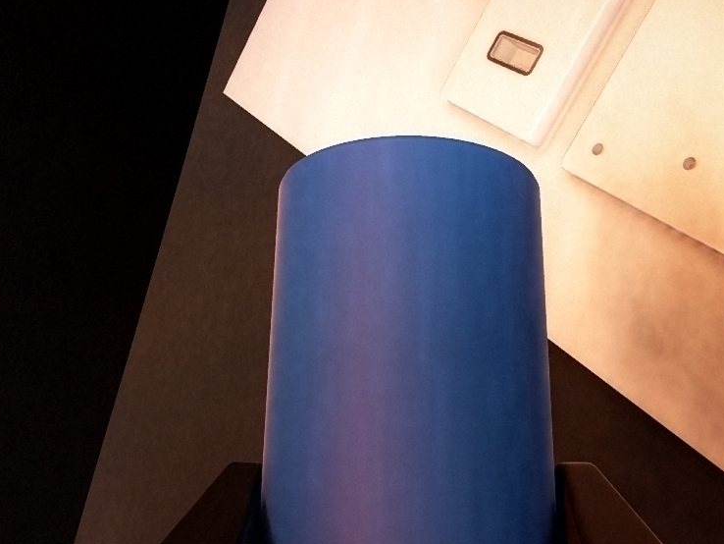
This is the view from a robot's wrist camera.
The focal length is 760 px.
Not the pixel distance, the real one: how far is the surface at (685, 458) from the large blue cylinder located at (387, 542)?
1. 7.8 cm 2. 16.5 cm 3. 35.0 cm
2. 16.5 cm
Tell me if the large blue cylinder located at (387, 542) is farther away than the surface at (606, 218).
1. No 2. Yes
1. No
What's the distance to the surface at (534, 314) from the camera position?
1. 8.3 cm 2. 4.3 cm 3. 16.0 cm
1. 8.3 cm
